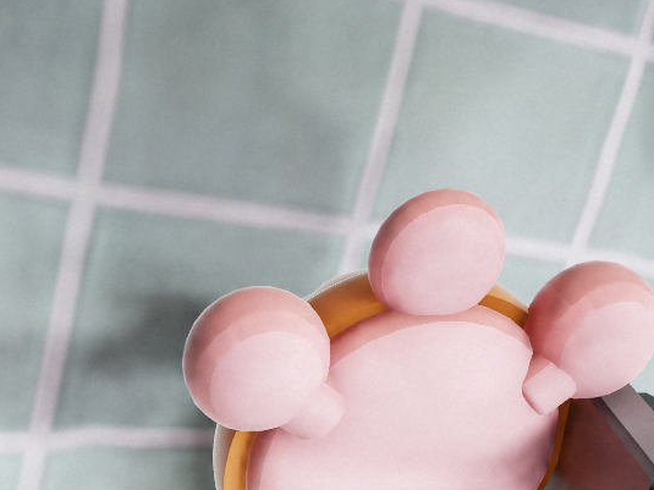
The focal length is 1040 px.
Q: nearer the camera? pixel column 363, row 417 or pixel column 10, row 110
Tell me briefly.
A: Closer: pixel column 363, row 417
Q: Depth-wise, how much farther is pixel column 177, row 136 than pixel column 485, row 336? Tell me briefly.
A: Looks like 3.2 cm.
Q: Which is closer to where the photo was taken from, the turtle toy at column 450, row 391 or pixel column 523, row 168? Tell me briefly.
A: That's the turtle toy at column 450, row 391.
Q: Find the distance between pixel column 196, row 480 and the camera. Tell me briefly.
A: Around 17.2 cm.
